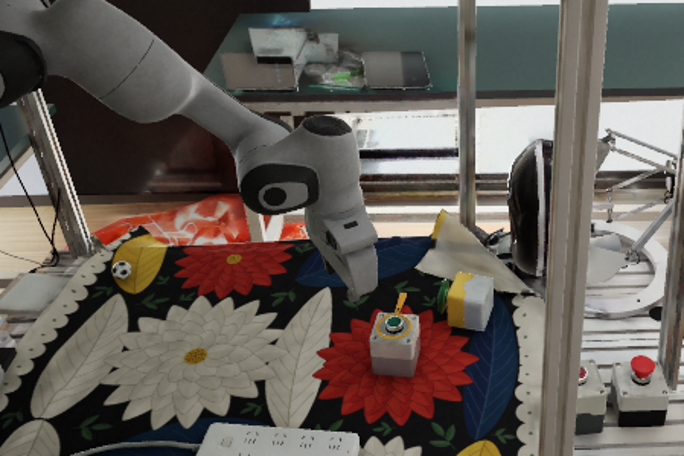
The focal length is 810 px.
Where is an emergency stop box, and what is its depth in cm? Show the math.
Location: (632, 395)
Endpoints: (640, 355), (640, 426)
Span in the image = 426 - 355 = 71 px
Physical span ≈ 10.8 cm
Depth = focal length · physical span / span in the image = 810 · 10.8 / 71 = 123.2 cm
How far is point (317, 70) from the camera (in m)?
2.353
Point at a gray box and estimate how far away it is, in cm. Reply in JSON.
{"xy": [405, 359], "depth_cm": 130.0}
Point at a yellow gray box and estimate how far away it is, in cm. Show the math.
Location: (473, 293)
Endpoints: (437, 296), (493, 305)
Span in the image = √((493 - 437)² + (305 - 296)²) = 57 px
Physical span ≈ 10.1 cm
Depth = focal length · physical span / span in the image = 810 · 10.1 / 57 = 143.5 cm
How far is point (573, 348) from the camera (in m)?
0.747
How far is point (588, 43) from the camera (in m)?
0.608
